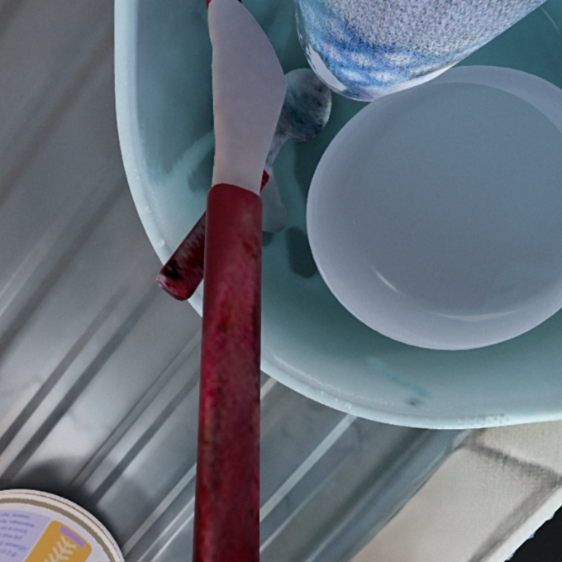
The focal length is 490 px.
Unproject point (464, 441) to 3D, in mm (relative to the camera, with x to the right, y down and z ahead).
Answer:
(91, 80, 246)

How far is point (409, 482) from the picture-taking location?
24.7cm

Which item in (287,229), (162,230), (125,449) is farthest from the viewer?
(125,449)

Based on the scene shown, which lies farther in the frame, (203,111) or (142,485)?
(142,485)

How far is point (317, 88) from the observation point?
8.79 inches

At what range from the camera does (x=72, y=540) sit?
24.2 cm

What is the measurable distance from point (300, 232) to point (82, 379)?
13.4 cm

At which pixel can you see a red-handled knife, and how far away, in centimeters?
(233, 268), 9.5 centimeters

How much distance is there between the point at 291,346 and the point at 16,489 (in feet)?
0.587

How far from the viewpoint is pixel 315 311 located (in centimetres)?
23.6

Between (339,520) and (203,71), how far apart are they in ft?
0.730

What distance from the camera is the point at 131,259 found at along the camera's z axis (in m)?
0.241

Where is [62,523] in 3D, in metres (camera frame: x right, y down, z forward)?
(-0.112, 0.124, 0.246)

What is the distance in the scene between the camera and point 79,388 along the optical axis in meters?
0.251

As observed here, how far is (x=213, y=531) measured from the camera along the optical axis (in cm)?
7.9

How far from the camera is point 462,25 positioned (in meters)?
0.122

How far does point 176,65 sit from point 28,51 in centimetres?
9.2

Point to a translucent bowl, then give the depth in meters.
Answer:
[420, 169], 0.178 meters

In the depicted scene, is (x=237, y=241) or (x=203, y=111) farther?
(x=203, y=111)
